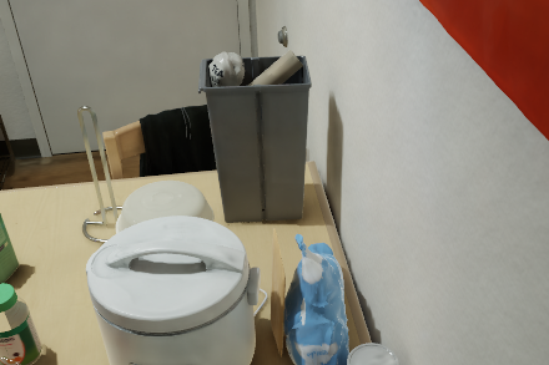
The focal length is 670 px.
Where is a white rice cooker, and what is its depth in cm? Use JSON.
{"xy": [175, 349], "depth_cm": 104.9}
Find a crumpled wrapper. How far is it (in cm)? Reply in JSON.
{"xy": [223, 70], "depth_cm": 139.0}
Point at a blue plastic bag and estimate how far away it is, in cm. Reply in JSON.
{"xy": [311, 312], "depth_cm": 116.4}
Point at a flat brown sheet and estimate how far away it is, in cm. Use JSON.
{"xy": [281, 279], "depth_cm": 115.1}
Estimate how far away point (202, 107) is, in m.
1.78
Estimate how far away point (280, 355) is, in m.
1.26
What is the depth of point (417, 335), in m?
1.05
